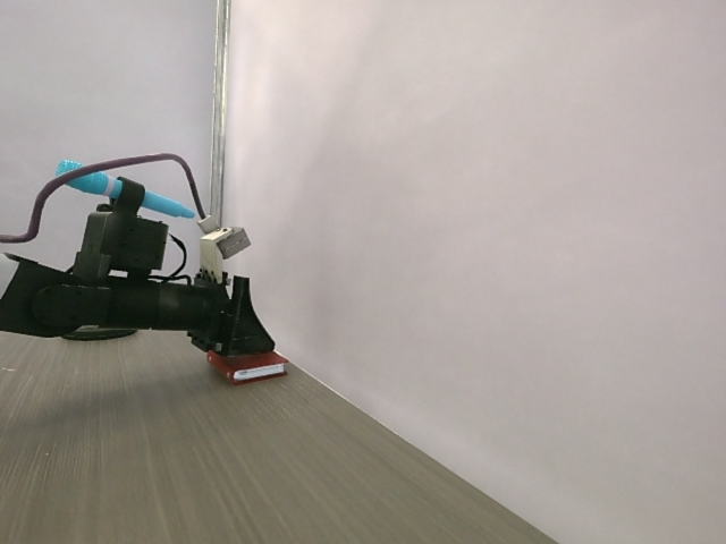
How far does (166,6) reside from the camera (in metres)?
0.92

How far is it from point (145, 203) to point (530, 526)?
74.0cm

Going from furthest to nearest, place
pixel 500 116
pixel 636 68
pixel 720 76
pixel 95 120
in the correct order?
pixel 95 120 > pixel 500 116 > pixel 636 68 > pixel 720 76

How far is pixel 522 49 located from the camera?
0.28m

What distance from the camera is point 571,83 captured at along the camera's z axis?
24.6 centimetres

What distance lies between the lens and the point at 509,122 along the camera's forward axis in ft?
0.93

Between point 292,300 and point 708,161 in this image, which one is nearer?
point 708,161

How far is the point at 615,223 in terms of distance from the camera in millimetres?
223

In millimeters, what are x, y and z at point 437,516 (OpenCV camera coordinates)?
(50, 164, 229)

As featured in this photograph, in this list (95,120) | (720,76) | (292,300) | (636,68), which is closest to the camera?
(720,76)

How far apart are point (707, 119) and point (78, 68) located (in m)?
1.16

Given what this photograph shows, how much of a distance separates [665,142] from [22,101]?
1.15 m

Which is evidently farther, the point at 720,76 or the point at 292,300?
the point at 292,300

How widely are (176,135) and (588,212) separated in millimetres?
1046

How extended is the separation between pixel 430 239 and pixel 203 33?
104.3cm

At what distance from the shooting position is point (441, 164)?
0.34 metres

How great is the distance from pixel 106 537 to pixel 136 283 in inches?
9.44

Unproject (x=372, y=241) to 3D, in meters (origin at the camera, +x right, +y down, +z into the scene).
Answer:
(0.012, -0.038, 0.430)

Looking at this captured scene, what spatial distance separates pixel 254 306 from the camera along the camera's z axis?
77.3 centimetres

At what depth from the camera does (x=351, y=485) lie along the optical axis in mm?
254

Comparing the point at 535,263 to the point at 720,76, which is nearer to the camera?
the point at 720,76

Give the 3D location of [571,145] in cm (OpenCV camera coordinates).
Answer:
(14.9, -9.1, 24.6)

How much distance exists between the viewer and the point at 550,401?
254mm
